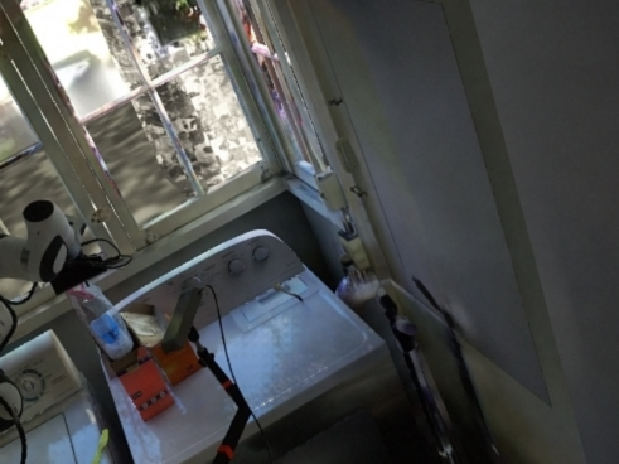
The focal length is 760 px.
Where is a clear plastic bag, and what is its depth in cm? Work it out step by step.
Pixel: (92, 314)
Opposite edges: (88, 328), (114, 308)
Apparent span = √((114 − 88)² + (328 − 308)²) = 33 px
Actual span ≈ 8.8 cm
Distance from the camera = focal length × actual span / apparent span = 760 × 8.8 / 33 = 202.7 cm
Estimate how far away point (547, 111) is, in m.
1.068
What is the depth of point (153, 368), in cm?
204.2
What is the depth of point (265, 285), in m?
2.395
